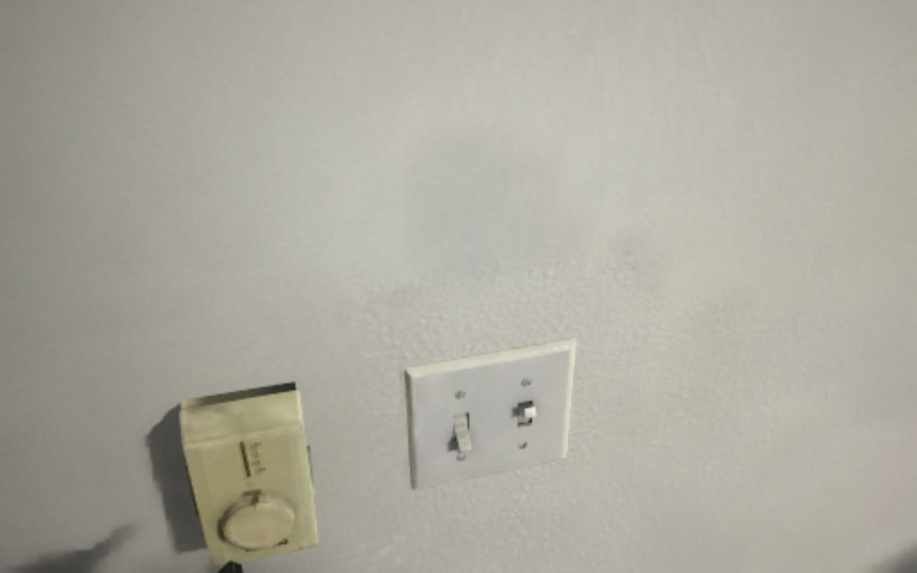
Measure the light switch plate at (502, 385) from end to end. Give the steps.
Actual size ≈ 11.4 cm
Opposite edges: (408, 429), (571, 399)
Apparent size = sqrt((571 - 408)^2 + (429 - 399)^2) = 166 px
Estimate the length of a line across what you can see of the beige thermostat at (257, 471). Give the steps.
Actual size ≈ 7.2 cm
Opposite edges: (190, 484), (311, 462)
Apparent size = sqrt((311 - 190)^2 + (484 - 462)^2) = 123 px
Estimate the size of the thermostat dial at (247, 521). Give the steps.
Actual size ≈ 4.3 cm
Opposite edges: (222, 521), (293, 521)
Apparent size = 293 - 222 = 71 px
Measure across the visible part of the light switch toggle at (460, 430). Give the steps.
Actual size ≈ 2.6 cm
Opposite edges: (458, 413), (464, 452)
Apparent size = sqrt((464 - 458)^2 + (452 - 413)^2) = 39 px
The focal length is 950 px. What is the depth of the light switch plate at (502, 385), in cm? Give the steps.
Distance from the camera = focal length * actual size / apparent size = 950 * 11.4 / 166 = 65.2 cm
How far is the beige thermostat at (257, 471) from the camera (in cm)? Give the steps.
Distance from the camera = focal length * actual size / apparent size = 950 * 7.2 / 123 = 55.6 cm
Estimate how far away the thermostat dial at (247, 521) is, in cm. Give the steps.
Distance from the camera = focal length * actual size / apparent size = 950 * 4.3 / 71 = 57.5 cm
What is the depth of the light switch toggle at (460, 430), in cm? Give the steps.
Distance from the camera = focal length * actual size / apparent size = 950 * 2.6 / 39 = 63.3 cm
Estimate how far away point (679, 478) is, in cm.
74.9
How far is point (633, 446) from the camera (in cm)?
71.1
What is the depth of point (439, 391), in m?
0.619
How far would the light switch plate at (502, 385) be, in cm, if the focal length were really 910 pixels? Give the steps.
Distance from the camera = focal length * actual size / apparent size = 910 * 11.4 / 166 = 62.5 cm
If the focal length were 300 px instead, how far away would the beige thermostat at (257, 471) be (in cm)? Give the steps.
Distance from the camera = focal length * actual size / apparent size = 300 * 7.2 / 123 = 17.6 cm
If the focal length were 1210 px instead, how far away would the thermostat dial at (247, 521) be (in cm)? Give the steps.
Distance from the camera = focal length * actual size / apparent size = 1210 * 4.3 / 71 = 73.3 cm
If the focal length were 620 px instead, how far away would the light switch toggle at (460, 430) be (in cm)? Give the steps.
Distance from the camera = focal length * actual size / apparent size = 620 * 2.6 / 39 = 41.3 cm
